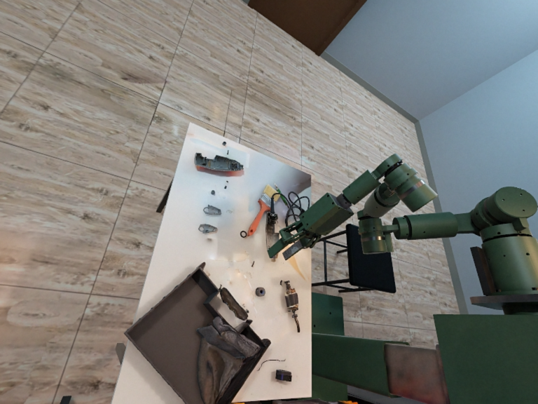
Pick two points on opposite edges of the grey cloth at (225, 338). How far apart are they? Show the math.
Actual size ≈ 12.4 cm
Endpoints: (208, 326), (249, 356)
Size in pixels = sqrt((249 - 208)^2 + (356 - 326)^2) = 51 px
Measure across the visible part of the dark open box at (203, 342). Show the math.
Actual size ≈ 27.7 cm
Endpoints: (163, 297), (242, 386)
Size in pixels = sqrt((242 - 163)^2 + (386 - 297)^2) = 119 px
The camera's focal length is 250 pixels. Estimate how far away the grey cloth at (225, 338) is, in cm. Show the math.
Depth = focal length * actual size / size in pixels = 250 * 12.4 / 51 = 60.8 cm
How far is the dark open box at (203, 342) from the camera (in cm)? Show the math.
Depth = focal length * actual size / size in pixels = 250 * 27.7 / 119 = 58.2 cm
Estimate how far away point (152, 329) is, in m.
0.566
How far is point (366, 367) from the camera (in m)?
0.798
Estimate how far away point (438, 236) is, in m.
0.731
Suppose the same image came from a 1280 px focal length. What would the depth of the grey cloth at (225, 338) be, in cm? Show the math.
Depth = focal length * actual size / size in pixels = 1280 * 12.4 / 51 = 311.2 cm
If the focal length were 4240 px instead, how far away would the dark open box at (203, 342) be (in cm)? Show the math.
Depth = focal length * actual size / size in pixels = 4240 * 27.7 / 119 = 987.0 cm
